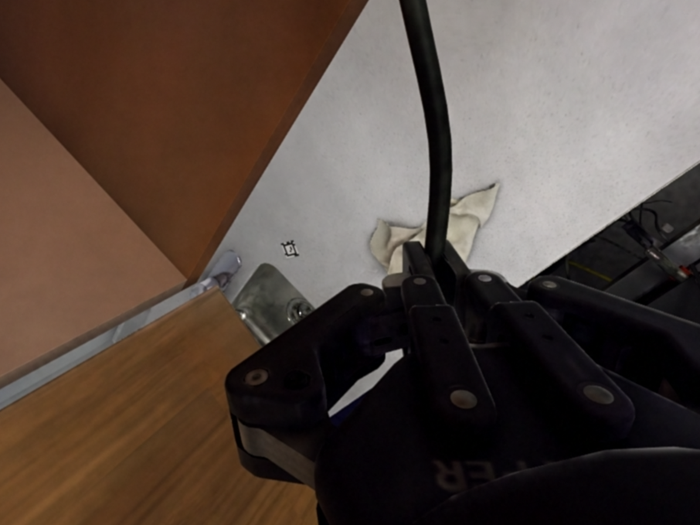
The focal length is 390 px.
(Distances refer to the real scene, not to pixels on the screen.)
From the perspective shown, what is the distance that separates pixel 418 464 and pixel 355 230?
75.7 cm

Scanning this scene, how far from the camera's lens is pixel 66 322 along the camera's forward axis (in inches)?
9.28

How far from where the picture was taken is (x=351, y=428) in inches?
3.09

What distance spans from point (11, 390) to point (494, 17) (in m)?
1.348

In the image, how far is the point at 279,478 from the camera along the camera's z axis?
0.307 feet

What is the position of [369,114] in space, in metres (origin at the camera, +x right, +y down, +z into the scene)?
(0.037, -0.276, 0.716)

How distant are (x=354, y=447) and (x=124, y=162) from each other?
11.77 inches

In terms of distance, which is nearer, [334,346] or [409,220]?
[334,346]

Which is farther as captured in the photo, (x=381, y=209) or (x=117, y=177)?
(x=381, y=209)

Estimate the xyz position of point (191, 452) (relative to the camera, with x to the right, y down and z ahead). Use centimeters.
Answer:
(-10.3, 12.3, 24.9)

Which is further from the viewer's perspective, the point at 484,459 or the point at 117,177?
the point at 117,177

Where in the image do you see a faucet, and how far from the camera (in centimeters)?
(227,264), 100.3 centimeters

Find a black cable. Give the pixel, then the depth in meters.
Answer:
[423, 56], 0.127 meters

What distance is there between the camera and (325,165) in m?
0.794

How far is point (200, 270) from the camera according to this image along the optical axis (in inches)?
12.40

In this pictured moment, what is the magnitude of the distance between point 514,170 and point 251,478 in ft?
1.945

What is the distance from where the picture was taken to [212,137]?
0.805 feet

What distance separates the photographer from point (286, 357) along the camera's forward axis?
9.5 cm

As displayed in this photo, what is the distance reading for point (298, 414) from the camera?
8.4 centimetres
